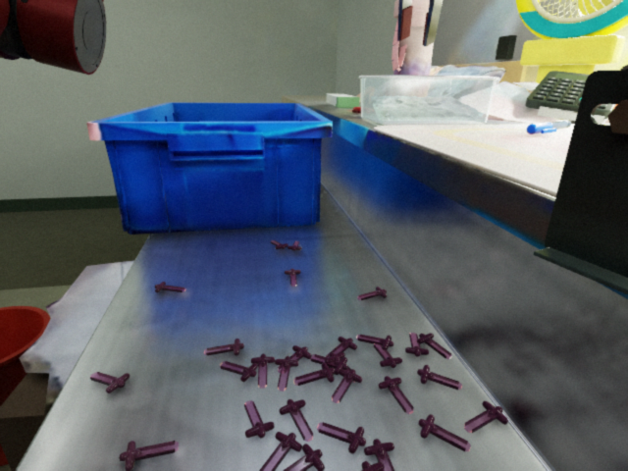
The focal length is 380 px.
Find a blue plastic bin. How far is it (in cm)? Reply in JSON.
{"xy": [211, 183], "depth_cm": 51.2}
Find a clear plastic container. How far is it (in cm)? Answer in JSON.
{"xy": [388, 95], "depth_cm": 49.6}
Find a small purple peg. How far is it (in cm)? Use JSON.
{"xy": [224, 348], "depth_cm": 30.0}
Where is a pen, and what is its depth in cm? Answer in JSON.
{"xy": [540, 130], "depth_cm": 41.1}
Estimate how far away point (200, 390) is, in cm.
26.5
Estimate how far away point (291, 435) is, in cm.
22.6
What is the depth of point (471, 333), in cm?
28.4
